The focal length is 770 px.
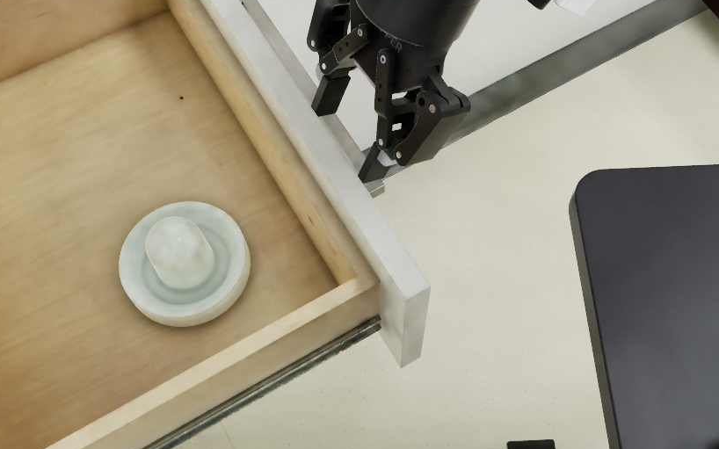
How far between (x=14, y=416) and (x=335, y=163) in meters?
0.31

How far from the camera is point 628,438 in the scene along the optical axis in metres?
0.38

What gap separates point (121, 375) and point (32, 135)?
24.2 cm

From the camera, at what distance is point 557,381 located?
4.201 feet

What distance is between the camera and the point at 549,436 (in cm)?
124.2

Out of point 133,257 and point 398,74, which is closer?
point 398,74

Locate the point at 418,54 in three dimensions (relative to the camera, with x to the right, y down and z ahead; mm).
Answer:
(36, -104, 470)

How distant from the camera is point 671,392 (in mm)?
386

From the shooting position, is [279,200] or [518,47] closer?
[279,200]

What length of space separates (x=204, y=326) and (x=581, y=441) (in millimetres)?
836

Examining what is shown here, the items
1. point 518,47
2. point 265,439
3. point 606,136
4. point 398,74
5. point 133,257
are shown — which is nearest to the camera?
point 398,74

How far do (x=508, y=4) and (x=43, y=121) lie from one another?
0.77 meters

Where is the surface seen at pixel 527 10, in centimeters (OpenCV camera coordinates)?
(27.6, -35.0, 125.6)

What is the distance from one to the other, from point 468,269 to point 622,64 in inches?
22.12

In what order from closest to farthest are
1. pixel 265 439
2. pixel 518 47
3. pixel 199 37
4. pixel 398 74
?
pixel 398 74 < pixel 199 37 < pixel 265 439 < pixel 518 47

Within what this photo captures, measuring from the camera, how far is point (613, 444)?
38.6 cm

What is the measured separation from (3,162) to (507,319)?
35.08 inches

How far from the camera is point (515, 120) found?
1.51 metres

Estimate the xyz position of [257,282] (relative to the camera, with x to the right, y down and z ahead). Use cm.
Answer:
(-8.2, 4.6, 62.0)

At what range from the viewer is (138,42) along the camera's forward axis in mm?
731

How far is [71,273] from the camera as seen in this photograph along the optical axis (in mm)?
628

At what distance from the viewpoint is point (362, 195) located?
51.1 centimetres
